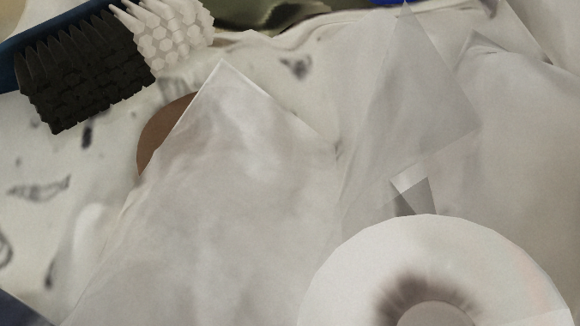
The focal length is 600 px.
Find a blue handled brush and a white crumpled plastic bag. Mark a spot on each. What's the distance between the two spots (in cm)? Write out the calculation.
Blue handled brush: pixel (111, 51), depth ~ 38.0 cm
White crumpled plastic bag: pixel (434, 117), depth ~ 31.9 cm
Difference in the image plane ~ 20.0 cm
Depth difference = 38.0 - 31.9 = 6.1 cm
Distance = sqrt(difference in the image plane**2 + depth difference**2) = sqrt(20.0**2 + 6.1**2) = 20.9 cm
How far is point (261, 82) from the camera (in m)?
0.405
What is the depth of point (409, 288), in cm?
14.5
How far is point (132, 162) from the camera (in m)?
0.378
